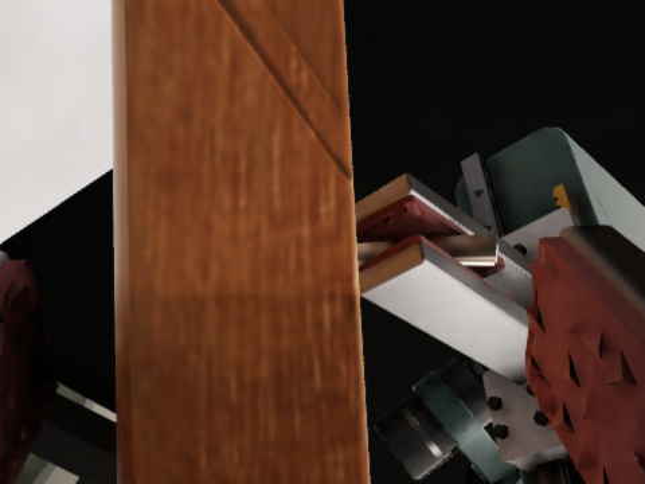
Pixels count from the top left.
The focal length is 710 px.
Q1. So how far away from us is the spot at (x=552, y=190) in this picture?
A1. About 0.230 metres

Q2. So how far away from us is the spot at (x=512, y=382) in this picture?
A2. About 0.197 metres

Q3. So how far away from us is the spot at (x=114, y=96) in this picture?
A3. About 0.063 metres

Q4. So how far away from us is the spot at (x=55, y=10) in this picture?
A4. About 0.255 metres

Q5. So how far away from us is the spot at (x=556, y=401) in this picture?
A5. About 0.068 metres

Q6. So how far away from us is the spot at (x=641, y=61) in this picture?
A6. About 1.101 metres

